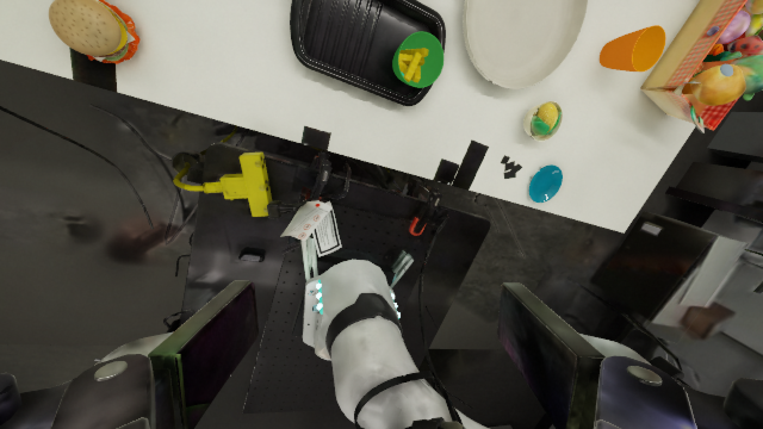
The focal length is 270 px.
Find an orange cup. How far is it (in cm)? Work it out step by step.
Pixel: (645, 43)
Opposite edges: (627, 33), (640, 71)
Size in the image = √((640 - 627)² + (71 - 33)²) = 40 px
Real size ≈ 8.0 cm
Depth = focal length · real size / size in the image = 270 · 8.0 / 40 = 54.0 cm
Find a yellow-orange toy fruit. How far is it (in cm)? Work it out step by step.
Pixel: (729, 78)
Opposite edges: (708, 69), (718, 104)
Size in the image = √((718 - 708)² + (104 - 69)²) = 36 px
Real size ≈ 7.6 cm
Depth = focal length · real size / size in the image = 270 · 7.6 / 36 = 57.0 cm
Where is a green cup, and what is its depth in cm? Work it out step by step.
Pixel: (430, 68)
Opposite edges: (399, 46), (440, 73)
Size in the image = √((440 - 399)² + (73 - 46)²) = 49 px
Real size ≈ 8.1 cm
Depth = focal length · real size / size in the image = 270 · 8.1 / 49 = 44.6 cm
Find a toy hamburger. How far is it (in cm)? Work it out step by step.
Pixel: (112, 32)
Opposite edges: (78, 52), (108, 3)
Size in the image = √((108 - 78)² + (52 - 3)²) = 57 px
Real size ≈ 7.9 cm
Depth = focal length · real size / size in the image = 270 · 7.9 / 57 = 37.4 cm
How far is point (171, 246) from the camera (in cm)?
126.6
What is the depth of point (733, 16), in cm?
52.8
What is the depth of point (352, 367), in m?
0.344
